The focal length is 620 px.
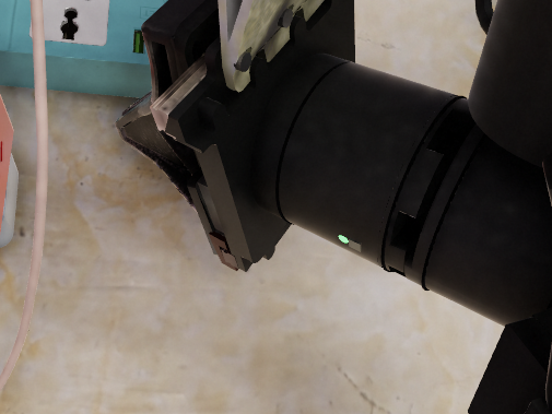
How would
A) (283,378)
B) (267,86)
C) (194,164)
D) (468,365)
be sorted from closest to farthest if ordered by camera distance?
(267,86) → (194,164) → (283,378) → (468,365)

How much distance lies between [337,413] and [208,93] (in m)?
0.180

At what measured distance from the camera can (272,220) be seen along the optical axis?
22.2 cm

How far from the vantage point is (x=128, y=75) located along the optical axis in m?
0.298

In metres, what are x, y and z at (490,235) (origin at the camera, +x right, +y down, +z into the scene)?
(0.054, 0.007, 0.158)

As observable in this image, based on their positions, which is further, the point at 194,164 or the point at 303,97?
the point at 194,164

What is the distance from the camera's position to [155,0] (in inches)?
11.91

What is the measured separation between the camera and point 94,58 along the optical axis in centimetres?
28.5

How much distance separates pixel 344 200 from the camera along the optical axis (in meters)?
0.178

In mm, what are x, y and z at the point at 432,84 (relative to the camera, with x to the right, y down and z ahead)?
(90, -70, 362)

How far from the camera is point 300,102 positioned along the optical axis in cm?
18.4

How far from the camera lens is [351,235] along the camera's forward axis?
183 millimetres

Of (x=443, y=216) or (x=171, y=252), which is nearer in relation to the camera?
(x=443, y=216)

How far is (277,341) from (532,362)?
177mm

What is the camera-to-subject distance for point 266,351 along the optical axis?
0.290 metres

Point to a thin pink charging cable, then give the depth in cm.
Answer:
(44, 153), 17.1 cm

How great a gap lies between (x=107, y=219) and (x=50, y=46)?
0.271ft

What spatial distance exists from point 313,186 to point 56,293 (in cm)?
15.2
